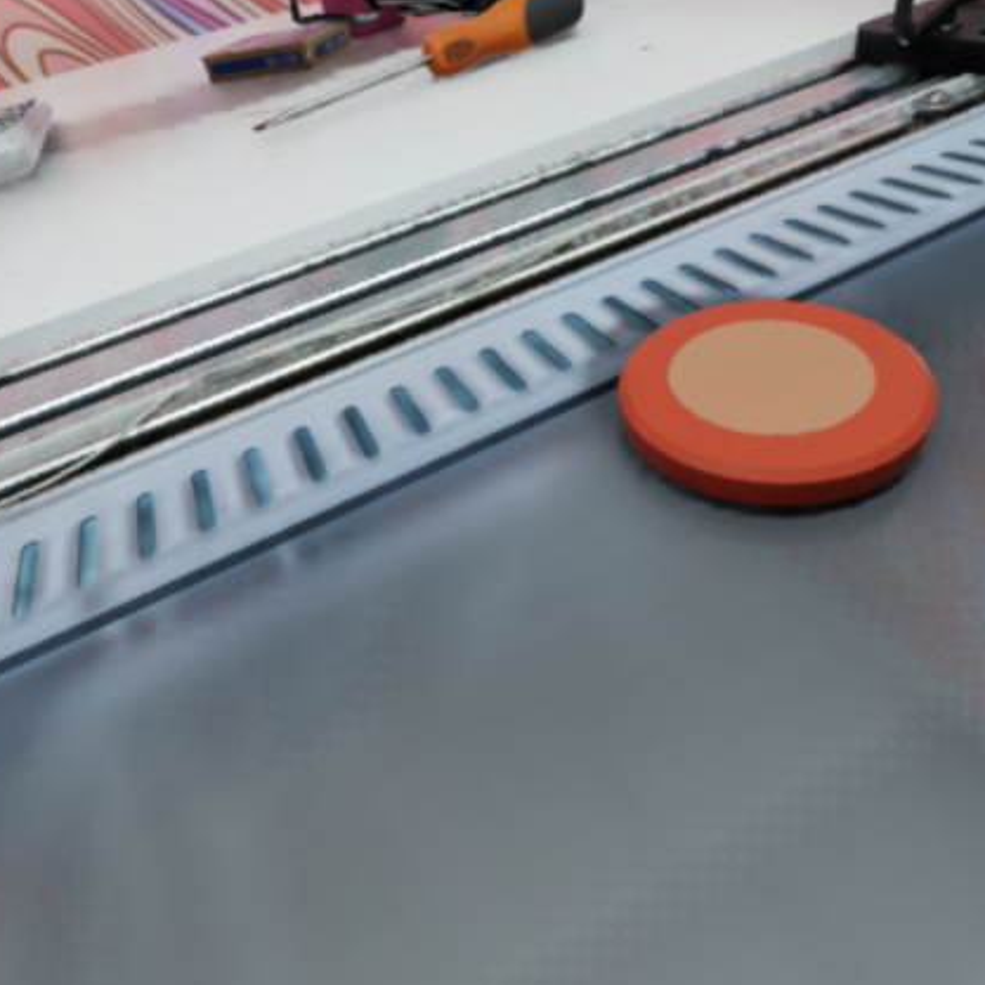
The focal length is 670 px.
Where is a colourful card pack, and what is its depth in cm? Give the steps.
Location: (336, 41)
Endpoints: (204, 66), (351, 40)
Size in the image = √((351 - 204)² + (66 - 40)²) = 149 px
Actual size ≈ 10.4 cm
Distance from the camera = focal length × actual size / size in the image = 670 × 10.4 / 149 = 46.8 cm
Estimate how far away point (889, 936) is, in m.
0.065
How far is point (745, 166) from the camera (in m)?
0.207
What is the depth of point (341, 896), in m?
0.076
